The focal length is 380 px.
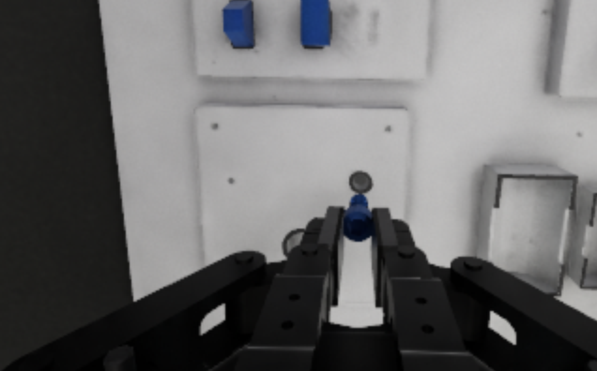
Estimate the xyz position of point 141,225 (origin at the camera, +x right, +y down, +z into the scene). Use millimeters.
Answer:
(-86, 20, 240)

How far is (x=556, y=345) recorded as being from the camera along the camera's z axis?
7.7cm

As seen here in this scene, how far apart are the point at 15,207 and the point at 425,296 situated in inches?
10.24

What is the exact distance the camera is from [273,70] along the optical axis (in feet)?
0.624

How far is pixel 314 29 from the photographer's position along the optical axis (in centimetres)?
16.6

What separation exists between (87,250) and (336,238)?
19.3 centimetres

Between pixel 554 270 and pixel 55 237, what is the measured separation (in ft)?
0.948

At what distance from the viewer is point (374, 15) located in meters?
0.174

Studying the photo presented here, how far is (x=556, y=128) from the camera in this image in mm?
181

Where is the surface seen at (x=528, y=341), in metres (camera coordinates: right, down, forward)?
(0.053, 0.035, 0.083)

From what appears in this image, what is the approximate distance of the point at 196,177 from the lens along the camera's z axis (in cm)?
22.5

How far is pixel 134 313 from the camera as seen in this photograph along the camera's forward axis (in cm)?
9.4

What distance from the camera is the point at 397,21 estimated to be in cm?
17.2

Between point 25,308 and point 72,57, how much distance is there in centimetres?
16.4

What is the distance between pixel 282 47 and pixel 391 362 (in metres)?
0.153

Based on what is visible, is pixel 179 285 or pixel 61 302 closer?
pixel 179 285

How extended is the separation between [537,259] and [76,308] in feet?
0.924

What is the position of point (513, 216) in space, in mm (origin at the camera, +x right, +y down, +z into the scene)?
(122, 16, 199)

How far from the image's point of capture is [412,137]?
197mm
